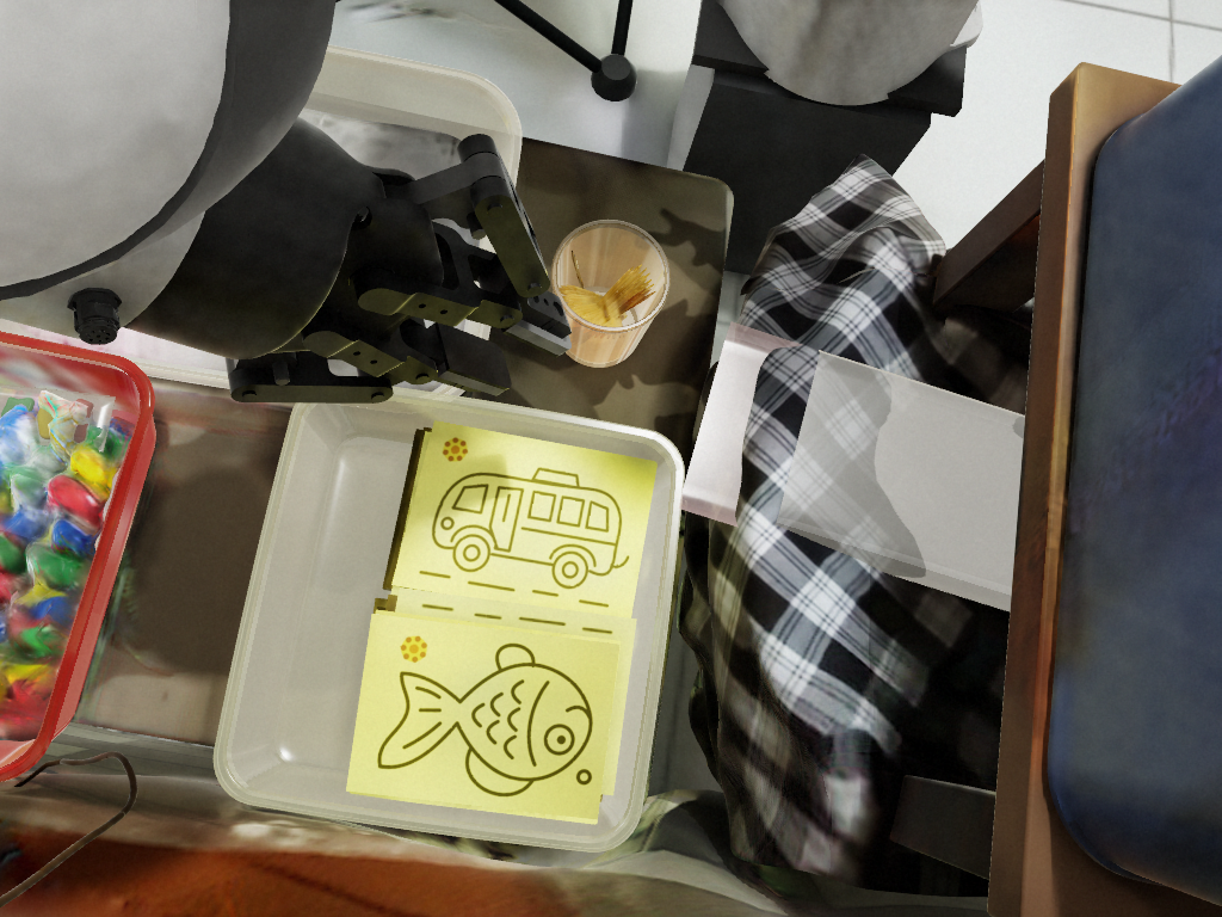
**Question:** Would you say the yellow fish card at pixel (x=481, y=701) is wider than 6 centimeters?
(a) Yes
(b) No
**Answer:** (a)

**Question:** distance the yellow fish card at pixel (x=481, y=701) and the red tray at pixel (x=23, y=352)
(a) 13.9 centimeters
(b) 28.2 centimeters
(c) 57.2 centimeters
**Answer:** (b)

**Question:** Could you tell me how long the yellow fish card at pixel (x=481, y=701) is in the real world?
(a) 6.1 centimeters
(b) 11.9 centimeters
**Answer:** (b)

